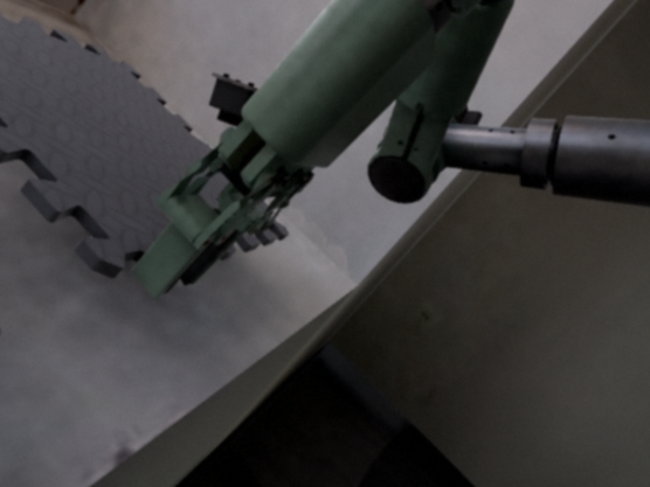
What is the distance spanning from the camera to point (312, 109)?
0.218 meters

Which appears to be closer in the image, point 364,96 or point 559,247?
point 364,96

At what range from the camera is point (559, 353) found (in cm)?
133.4

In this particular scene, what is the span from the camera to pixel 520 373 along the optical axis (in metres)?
1.376

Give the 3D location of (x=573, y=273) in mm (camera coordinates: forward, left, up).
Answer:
(1298, -683, -78)

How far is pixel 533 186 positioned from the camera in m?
0.442

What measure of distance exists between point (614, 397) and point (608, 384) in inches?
1.44

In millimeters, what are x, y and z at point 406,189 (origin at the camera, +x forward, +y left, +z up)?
(467, -82, 55)

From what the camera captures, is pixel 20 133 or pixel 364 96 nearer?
pixel 364 96

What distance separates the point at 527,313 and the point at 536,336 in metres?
0.069

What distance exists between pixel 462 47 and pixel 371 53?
5.76 inches

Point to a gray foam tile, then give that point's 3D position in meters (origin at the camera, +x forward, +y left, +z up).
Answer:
(36, 84), at (0.351, 0.212, 0.119)

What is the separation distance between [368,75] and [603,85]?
4.197ft

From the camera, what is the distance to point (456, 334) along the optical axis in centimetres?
142.6

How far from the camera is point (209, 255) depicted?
30.2 centimetres

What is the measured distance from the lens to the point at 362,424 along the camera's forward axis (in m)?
1.475

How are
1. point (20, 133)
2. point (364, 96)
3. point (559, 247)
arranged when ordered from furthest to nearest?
point (559, 247) > point (20, 133) > point (364, 96)

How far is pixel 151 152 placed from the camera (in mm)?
414
